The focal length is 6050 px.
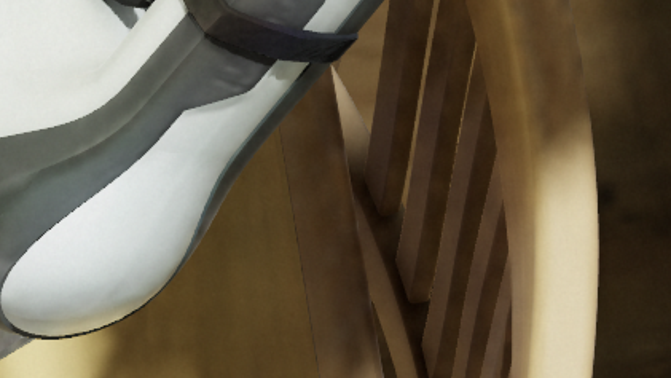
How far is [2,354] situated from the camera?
2.087m

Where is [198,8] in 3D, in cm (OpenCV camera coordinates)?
(-4.3, -5.7, 190.9)

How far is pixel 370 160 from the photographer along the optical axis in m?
2.692

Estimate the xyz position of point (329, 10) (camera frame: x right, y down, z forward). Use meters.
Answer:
(-0.002, -0.057, 1.922)

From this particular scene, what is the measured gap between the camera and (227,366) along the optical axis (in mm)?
2424

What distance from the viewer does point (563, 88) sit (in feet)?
7.739

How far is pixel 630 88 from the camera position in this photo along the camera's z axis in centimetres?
338.6

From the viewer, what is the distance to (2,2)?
197.5cm

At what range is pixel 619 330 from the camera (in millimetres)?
3308

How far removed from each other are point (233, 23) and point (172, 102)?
3.8 centimetres

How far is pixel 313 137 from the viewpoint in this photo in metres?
2.476

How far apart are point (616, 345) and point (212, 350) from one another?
2.952 feet

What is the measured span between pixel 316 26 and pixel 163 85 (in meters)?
0.052

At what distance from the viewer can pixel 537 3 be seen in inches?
93.65

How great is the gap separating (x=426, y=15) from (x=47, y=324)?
60.7 cm

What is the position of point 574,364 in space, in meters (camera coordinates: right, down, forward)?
(0.091, 0.067, 2.301)
